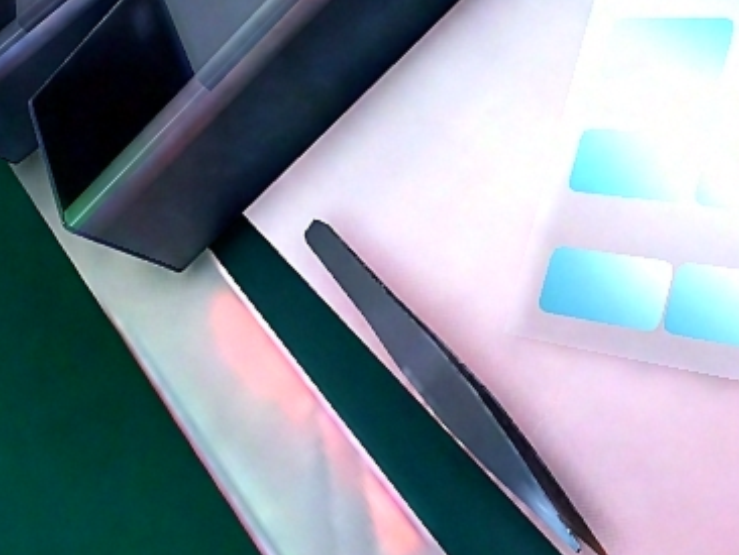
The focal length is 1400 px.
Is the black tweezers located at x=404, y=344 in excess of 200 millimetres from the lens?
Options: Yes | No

Yes

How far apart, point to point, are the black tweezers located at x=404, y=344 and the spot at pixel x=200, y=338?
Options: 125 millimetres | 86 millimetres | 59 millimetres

86 millimetres

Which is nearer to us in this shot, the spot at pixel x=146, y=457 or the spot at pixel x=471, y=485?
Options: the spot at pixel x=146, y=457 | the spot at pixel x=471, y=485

the spot at pixel x=471, y=485

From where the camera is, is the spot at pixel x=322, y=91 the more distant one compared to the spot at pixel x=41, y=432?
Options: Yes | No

No

